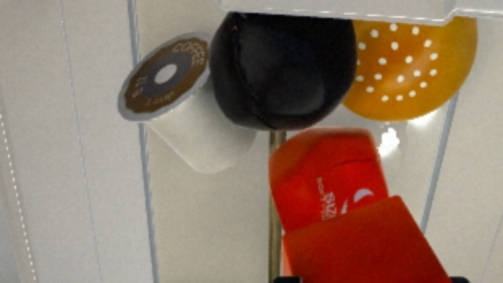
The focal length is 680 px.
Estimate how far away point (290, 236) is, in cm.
17.4
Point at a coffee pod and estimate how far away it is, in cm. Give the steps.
Position in the image: (211, 139)
Edges: (155, 50), (211, 172)
Apparent span = √((211 - 155)² + (172 - 50)²) = 134 px
True span ≈ 5.9 cm
Distance = focal length × true span / apparent span = 680 × 5.9 / 134 = 29.9 cm
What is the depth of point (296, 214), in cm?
30.6
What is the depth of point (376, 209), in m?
0.174
